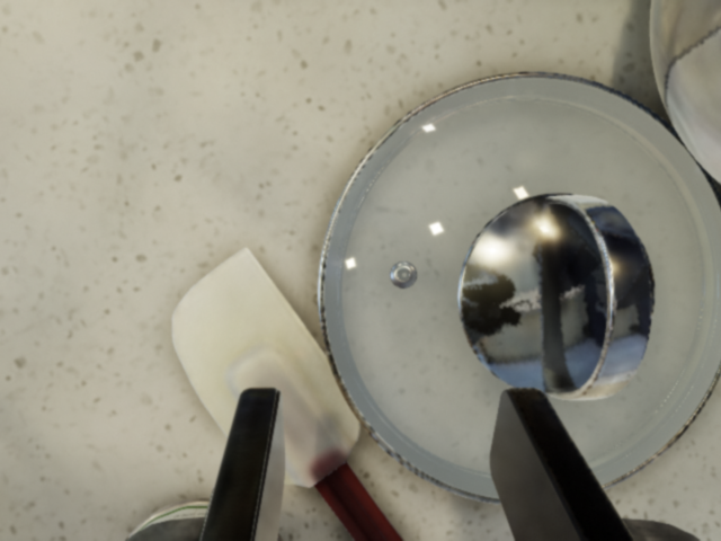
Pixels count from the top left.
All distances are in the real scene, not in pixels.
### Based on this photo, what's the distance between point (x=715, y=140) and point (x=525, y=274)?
Looks like 77 mm.

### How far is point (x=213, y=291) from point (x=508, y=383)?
They're about 118 mm apart.

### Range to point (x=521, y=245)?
Somewhere near 173 mm.

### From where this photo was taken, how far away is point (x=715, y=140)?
Approximately 169 mm.

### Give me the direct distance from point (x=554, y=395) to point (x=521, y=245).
Looks like 54 mm.

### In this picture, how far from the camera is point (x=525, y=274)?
It's about 171 mm away.

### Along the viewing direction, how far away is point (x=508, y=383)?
Close to 179 mm.

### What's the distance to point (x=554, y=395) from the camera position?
173 mm from the camera.

